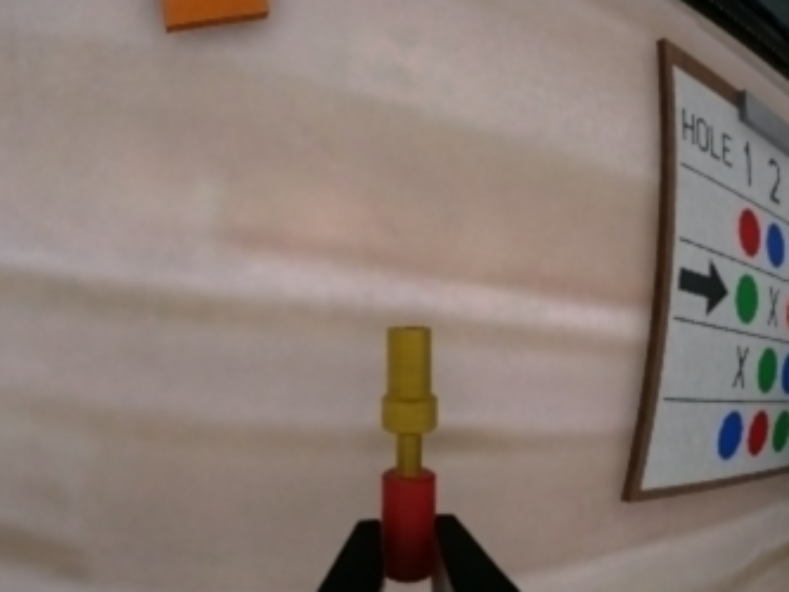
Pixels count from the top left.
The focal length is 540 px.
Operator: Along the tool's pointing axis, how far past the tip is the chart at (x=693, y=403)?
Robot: ~3.3 in
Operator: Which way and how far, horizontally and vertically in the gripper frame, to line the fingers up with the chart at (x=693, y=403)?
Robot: 4.7 in to the right, 1.2 in down
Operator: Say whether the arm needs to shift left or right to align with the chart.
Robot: right
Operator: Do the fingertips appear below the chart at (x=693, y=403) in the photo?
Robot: yes
